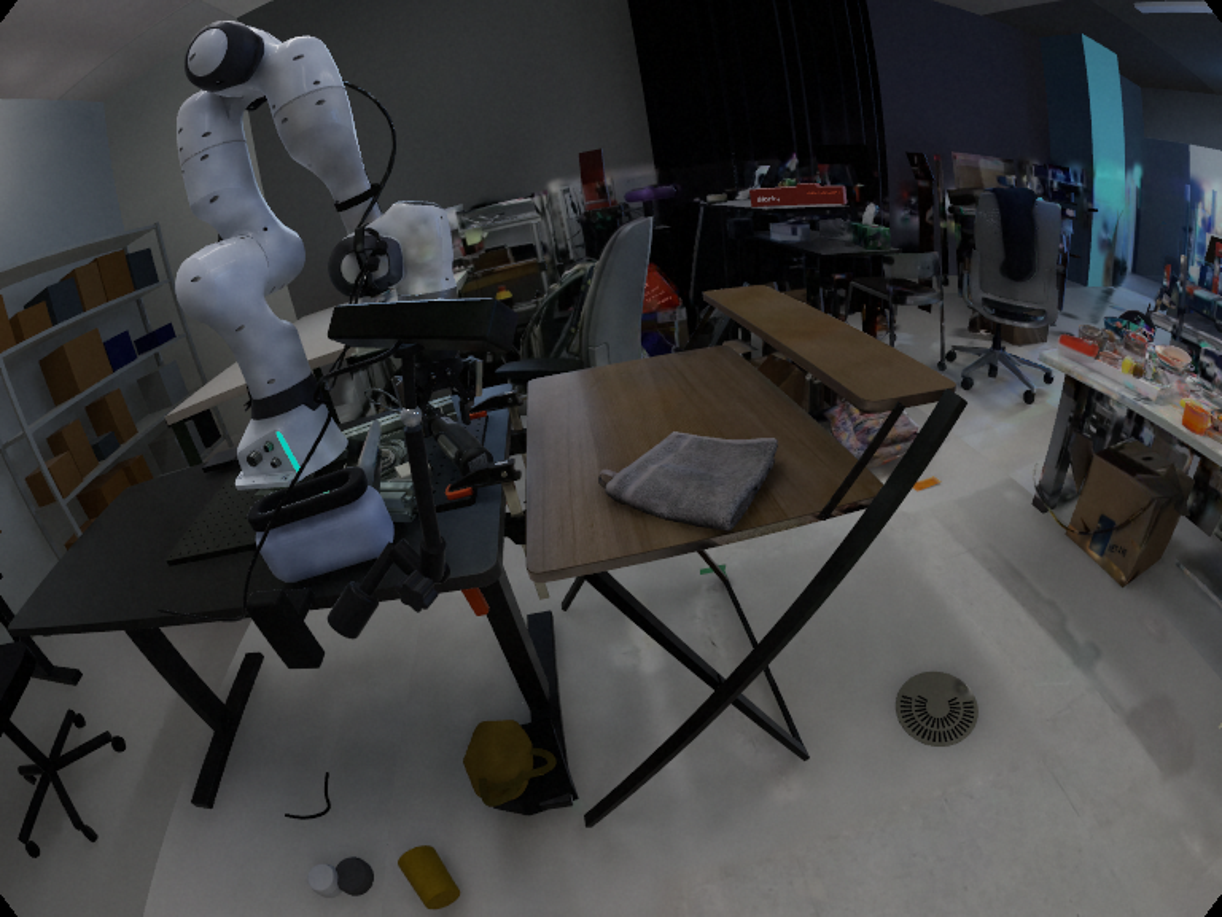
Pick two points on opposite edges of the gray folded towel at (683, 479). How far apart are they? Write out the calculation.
True size ≈ 19.5 cm
Edges: (607, 475), (761, 485)
Size in the image = sqrt((761 - 607)^2 + (485 - 475)^2) = 154 px
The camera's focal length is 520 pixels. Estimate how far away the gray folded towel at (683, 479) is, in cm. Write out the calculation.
Depth = focal length * true size / size in the image = 520 * 19.5 / 154 = 65.8 cm
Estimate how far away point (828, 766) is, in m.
0.902
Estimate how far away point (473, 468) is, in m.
0.701
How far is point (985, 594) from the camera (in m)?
1.183
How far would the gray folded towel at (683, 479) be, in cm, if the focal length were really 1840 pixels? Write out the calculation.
Depth = focal length * true size / size in the image = 1840 * 19.5 / 154 = 233.0 cm
